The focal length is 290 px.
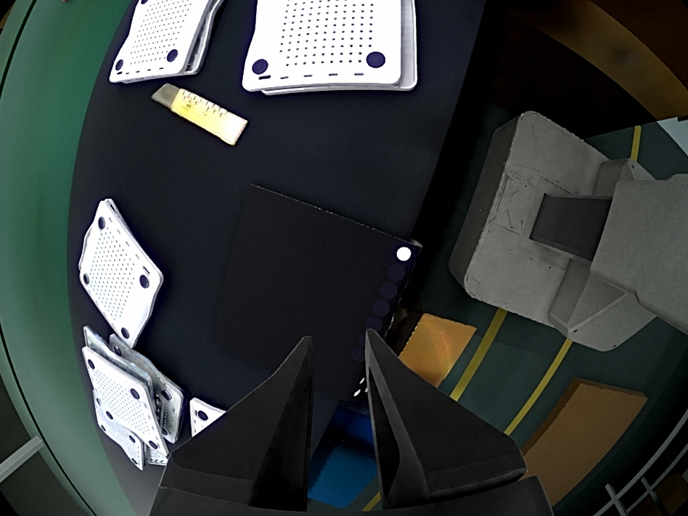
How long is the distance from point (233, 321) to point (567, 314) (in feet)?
2.35

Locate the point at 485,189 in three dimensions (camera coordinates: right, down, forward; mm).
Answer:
(372, -179, 683)

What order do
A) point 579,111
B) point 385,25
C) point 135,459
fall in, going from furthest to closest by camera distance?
point 579,111
point 135,459
point 385,25

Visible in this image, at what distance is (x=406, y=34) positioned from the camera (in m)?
0.14

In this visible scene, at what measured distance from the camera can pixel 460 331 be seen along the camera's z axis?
0.59m

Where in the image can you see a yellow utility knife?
[210,112]

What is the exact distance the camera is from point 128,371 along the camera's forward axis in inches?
7.90

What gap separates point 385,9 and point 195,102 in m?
0.15

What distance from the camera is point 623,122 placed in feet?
1.37

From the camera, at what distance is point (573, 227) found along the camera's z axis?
0.43 meters

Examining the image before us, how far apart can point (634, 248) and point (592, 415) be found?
4.093 feet

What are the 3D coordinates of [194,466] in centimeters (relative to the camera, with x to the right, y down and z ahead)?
(-2.7, 3.7, 3.7)

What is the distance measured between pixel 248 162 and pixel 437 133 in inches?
4.86

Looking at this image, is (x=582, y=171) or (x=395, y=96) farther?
(x=582, y=171)

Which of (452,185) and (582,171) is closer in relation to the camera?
(582,171)

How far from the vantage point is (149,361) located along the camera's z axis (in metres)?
0.23

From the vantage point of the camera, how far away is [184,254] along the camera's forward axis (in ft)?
0.66

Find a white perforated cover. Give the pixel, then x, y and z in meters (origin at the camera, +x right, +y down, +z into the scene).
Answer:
(168, 17), at (-0.148, -0.201, 0.150)

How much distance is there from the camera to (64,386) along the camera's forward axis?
33.0 centimetres
